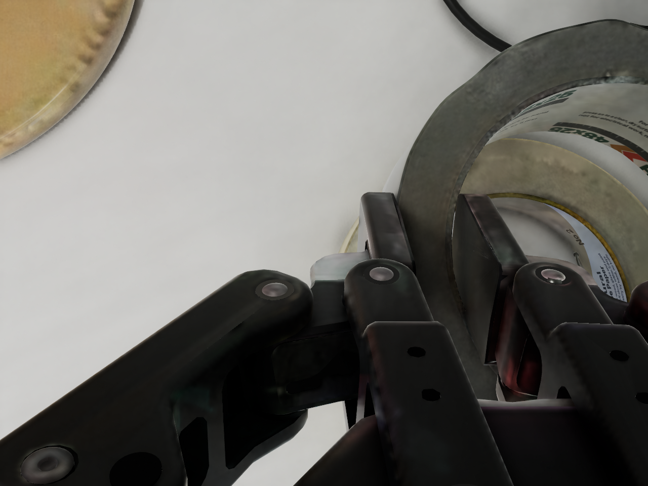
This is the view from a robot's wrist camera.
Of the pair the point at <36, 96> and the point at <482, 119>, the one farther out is the point at <36, 96>.
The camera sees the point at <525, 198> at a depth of 25cm.
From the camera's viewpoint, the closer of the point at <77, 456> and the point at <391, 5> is the point at <77, 456>.
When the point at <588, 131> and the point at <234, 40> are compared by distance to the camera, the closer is the point at <588, 131>.
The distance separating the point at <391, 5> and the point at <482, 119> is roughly 12cm.
